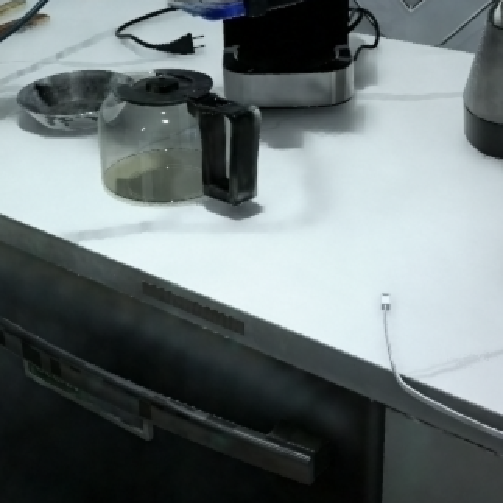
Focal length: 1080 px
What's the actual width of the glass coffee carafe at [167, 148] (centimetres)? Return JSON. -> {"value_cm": 15.0}
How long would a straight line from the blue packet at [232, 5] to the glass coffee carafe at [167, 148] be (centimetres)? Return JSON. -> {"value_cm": 17.7}
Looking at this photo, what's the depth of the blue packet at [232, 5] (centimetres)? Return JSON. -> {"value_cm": 103.3}
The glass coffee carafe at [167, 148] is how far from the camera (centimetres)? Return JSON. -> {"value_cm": 94.9}
